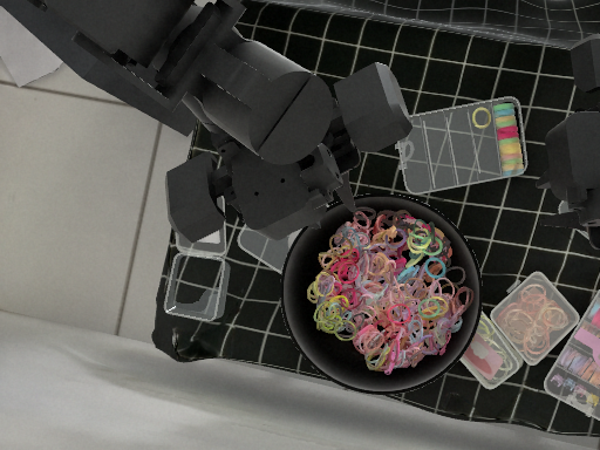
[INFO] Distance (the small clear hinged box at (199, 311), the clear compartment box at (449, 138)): 29.8 centimetres
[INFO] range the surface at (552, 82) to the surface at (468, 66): 8.1 centimetres
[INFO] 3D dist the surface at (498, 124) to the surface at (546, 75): 6.6 centimetres
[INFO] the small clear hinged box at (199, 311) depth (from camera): 97.8 centimetres
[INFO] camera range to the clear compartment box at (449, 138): 96.1 centimetres
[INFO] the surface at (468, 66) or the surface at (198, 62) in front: the surface at (198, 62)
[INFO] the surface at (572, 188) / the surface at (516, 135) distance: 35.2 centimetres
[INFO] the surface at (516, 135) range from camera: 93.6 centimetres
